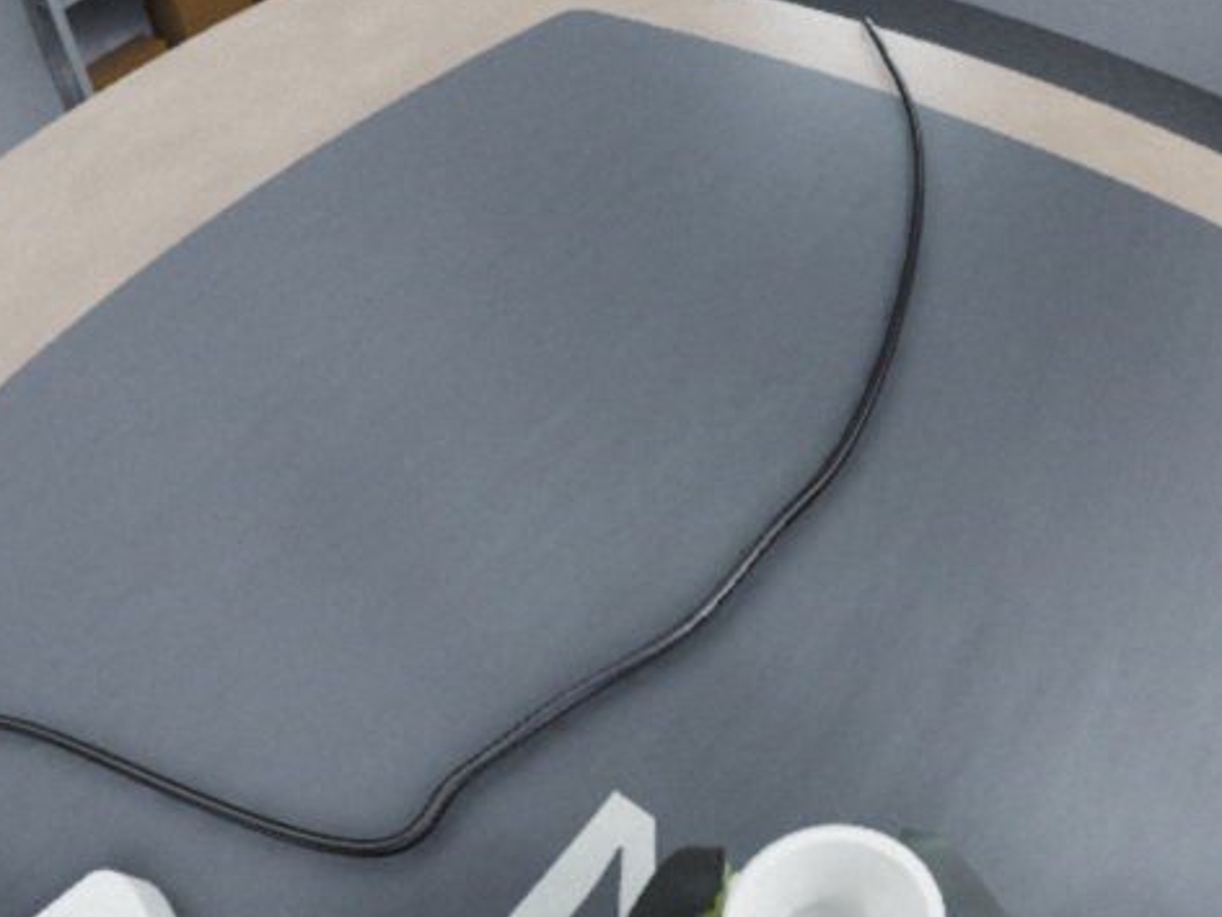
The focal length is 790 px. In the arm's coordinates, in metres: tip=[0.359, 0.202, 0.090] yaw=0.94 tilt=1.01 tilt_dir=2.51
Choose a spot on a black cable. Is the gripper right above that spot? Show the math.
Black cable: at (806, 496)
Where the gripper would land: (788, 892)
Gap right in the image: about 0.008 m
Gap up in the image: about 0.099 m
Image right, in the arm's axes = (cos(yaw), sin(yaw)) = (cos(0.94), sin(0.94)) = (0.590, 0.808)
Image up, in the arm's axes = (-sin(yaw), cos(yaw)) = (-0.808, 0.590)
Move = gap right * image right + gap up * image up = 0.008 * (0.590, 0.808) + 0.099 * (-0.808, 0.590) = (-0.075, 0.065) m
Target = tip + move = (0.359, 0.202) + (-0.075, 0.065) = (0.284, 0.267) m
Length of the move = sqrt((-0.075)^2 + 0.065^2) = 0.099 m
Lined up (within 0.02 m)? 0.099 >= 0.02, so no
